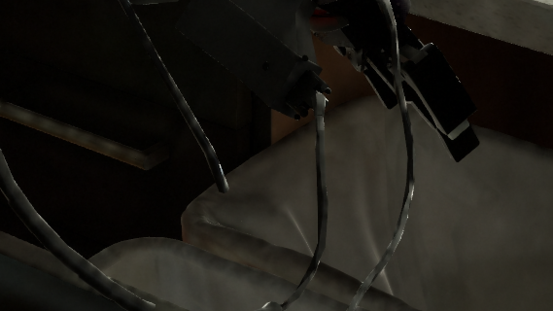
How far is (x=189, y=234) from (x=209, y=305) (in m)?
0.07

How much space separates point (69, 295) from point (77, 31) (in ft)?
1.94

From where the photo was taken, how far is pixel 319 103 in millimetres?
1262

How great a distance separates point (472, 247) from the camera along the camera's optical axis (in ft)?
5.70

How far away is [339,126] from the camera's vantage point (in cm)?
172.0

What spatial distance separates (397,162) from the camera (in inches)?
68.67

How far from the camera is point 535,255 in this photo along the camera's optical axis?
1.70 m

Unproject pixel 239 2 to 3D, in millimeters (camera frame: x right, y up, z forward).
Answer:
(-24, 99, 1355)

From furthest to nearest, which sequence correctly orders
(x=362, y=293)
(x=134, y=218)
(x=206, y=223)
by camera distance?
(x=134, y=218), (x=206, y=223), (x=362, y=293)

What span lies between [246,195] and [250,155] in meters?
0.08

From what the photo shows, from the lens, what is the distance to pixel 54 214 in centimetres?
184.5

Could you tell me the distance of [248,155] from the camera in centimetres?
169.1

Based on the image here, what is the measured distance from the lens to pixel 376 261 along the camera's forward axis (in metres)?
1.71

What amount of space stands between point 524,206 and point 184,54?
0.991 feet

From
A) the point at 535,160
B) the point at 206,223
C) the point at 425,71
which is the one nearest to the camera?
the point at 425,71

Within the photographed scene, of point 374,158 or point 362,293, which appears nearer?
point 362,293

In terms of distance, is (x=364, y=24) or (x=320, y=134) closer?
(x=320, y=134)

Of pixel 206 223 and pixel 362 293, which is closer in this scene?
pixel 362 293

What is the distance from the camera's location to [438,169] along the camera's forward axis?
68.14 inches

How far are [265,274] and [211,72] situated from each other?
0.23 metres

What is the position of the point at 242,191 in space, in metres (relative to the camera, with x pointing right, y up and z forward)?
(-0.026, -0.028, 1.619)

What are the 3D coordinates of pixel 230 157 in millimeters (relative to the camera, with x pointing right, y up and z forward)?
(-37, -2, 1681)

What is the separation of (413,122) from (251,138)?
142 millimetres
